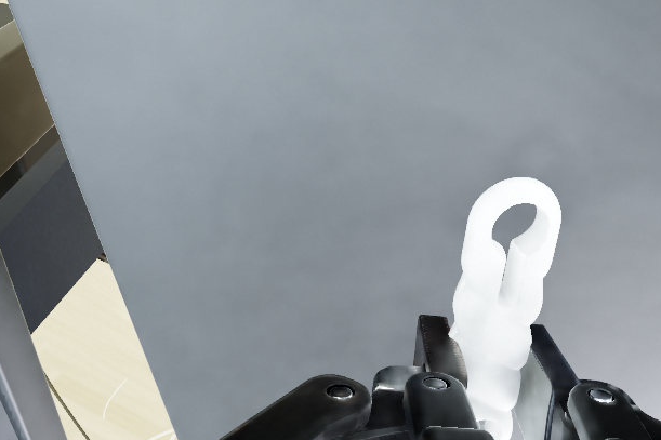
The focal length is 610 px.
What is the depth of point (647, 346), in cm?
24.3
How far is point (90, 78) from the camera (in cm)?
18.2
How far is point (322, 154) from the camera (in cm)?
19.6
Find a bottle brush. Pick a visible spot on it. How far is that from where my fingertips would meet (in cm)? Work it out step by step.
Where the fingertips would meet: at (475, 351), depth: about 16.9 cm
Bottle brush: at (485, 334), depth: about 14.4 cm
Ahead = object depth - fingertip depth = 14.4 - 16.9 = -2.5 cm
Right of the fingertips: about -0.2 cm
Down from the fingertips: about -1.0 cm
Total distance = sqrt(ahead^2 + right^2 + down^2) = sqrt((-2.5)^2 + (-0.2)^2 + (-1.0)^2) = 2.7 cm
